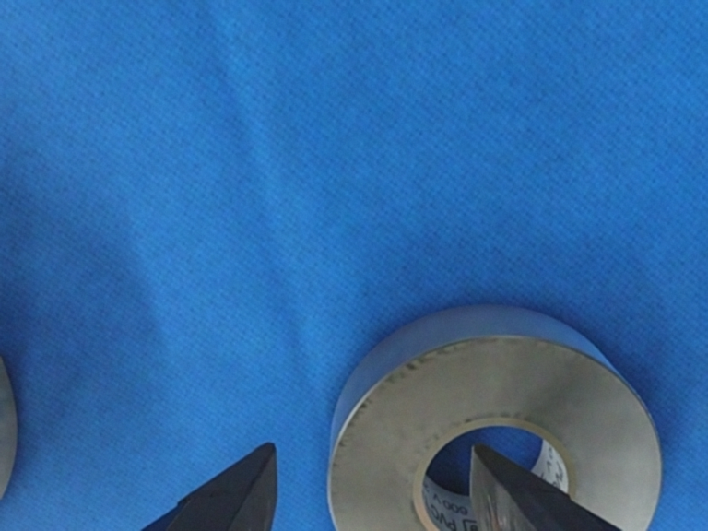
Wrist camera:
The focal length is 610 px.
Prompt: Can you tell how far the spot at <678, 284> is from the camera?
1. 2.7 inches 2. 5.6 inches
Response: 2

Prompt: How far away from the viewer does the spot at <373, 114> sit?
1. 5.2 inches 2. 3.0 inches
Response: 1

Prompt: Tell me if the spot at <324, 30> is beyond 9 inches from the camera.
1. No 2. Yes
Response: 1

Prompt: What's the distance from my viewpoint to the spot at <627, 253>?
1. 3.8 inches 2. 8.2 inches 3. 5.6 inches
Response: 3

Prompt: Depth estimate for the spot at <2, 300>, please.
1. 3.4 inches 2. 5.7 inches 3. 9.8 inches
Response: 2

